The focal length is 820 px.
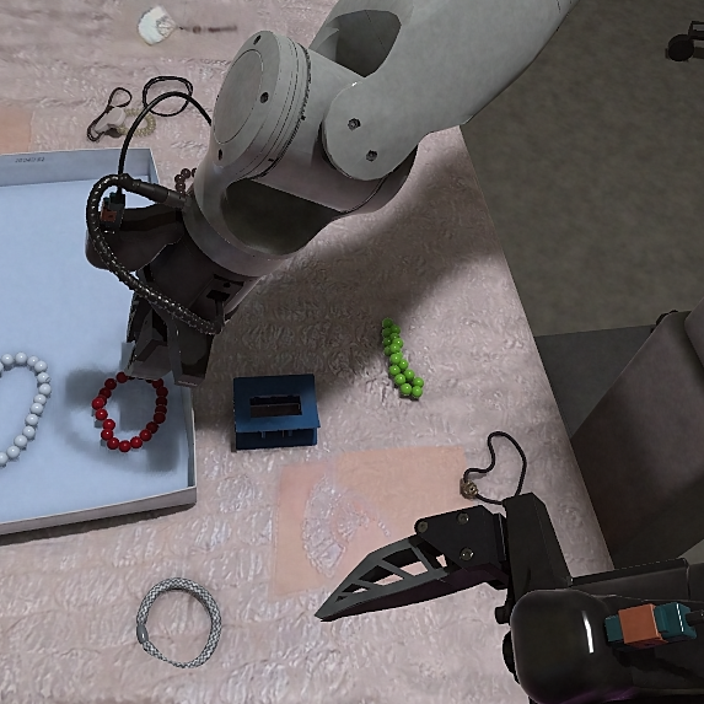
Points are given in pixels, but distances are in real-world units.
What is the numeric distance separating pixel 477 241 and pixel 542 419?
197mm

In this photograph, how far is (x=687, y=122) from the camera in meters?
1.755

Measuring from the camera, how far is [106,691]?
0.532 metres

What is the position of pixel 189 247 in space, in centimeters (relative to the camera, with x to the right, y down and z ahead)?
(-9.9, -6.4, 49.8)

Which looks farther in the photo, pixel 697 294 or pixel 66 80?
pixel 697 294

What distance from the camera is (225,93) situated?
17.41 inches

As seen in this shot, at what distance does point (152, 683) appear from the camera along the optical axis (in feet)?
1.766

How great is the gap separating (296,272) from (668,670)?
21.50 inches

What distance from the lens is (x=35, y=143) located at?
2.582 ft

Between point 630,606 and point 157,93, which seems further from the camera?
point 157,93

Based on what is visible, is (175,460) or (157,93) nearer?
(175,460)

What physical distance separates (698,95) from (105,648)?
1.747 meters

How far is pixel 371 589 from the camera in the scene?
35.9 cm

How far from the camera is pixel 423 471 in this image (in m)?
0.657

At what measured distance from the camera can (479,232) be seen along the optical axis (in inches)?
31.59

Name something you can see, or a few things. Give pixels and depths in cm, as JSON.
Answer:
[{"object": "red bead bracelet", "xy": [161, 402], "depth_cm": 64.8}, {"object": "green bead bracelet", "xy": [390, 350], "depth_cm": 69.7}, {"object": "white bead bracelet", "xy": [35, 408], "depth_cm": 63.0}, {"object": "grey braided hair tie", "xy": [143, 614], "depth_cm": 56.4}]

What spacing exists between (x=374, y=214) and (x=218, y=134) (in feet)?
1.213

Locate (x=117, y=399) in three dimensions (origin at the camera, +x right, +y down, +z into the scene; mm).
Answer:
(-187, 38, 654)
